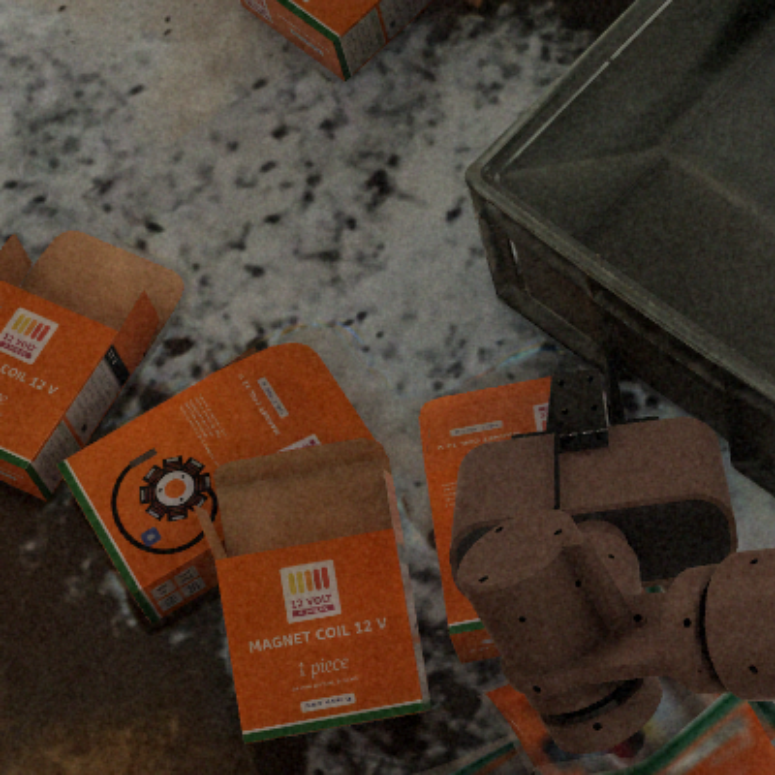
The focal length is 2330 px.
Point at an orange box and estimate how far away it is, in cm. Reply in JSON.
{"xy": [287, 607], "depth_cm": 133.1}
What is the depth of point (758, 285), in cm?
148.3
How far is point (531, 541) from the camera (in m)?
1.059
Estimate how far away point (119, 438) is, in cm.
141.8
